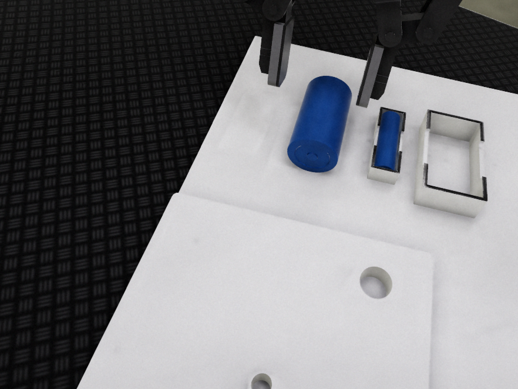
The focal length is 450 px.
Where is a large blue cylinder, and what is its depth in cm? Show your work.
Location: (326, 96)
Endpoints: (308, 171), (332, 76)
Size in pixels = √((332 − 308)² + (171 − 76)²) = 98 px
Actual size ≈ 6.6 cm
Distance from the camera = focal length × actual size / size in pixels = 450 × 6.6 / 98 = 30.3 cm
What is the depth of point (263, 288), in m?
0.228
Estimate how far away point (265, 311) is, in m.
0.221
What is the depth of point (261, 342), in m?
0.211
